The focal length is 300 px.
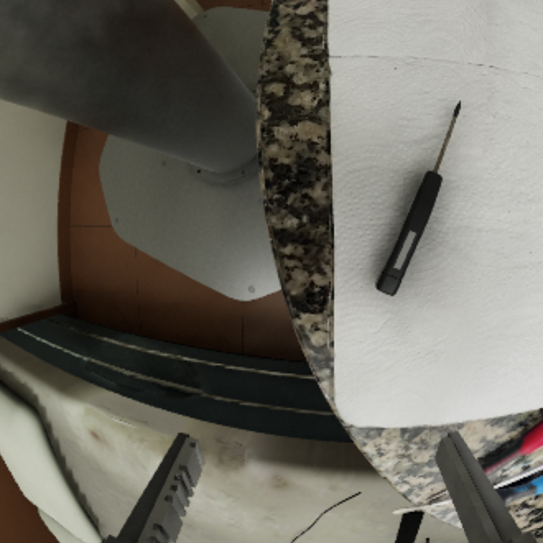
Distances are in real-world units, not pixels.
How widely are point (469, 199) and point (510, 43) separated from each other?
0.099 meters

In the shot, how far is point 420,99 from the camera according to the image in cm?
11.1

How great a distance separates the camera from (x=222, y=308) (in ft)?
3.254

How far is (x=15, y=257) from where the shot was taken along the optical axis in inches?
34.84

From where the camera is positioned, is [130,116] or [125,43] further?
[130,116]

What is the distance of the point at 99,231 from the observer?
109.7 centimetres

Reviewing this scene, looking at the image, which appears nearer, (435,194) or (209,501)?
(435,194)

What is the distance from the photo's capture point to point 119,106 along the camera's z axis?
8.36 inches

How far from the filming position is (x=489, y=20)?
0.297 ft

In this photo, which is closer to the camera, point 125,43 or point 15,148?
point 125,43

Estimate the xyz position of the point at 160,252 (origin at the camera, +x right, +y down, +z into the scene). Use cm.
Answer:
(-23.0, -3.6, 59.5)

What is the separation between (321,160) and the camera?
13.0cm

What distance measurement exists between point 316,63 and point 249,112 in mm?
312

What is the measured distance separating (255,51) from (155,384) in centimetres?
77.5

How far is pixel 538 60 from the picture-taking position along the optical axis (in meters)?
0.086

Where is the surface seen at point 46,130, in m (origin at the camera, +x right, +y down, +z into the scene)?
(-0.960, -0.541, 0.922)

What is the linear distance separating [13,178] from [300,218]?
125.8 cm
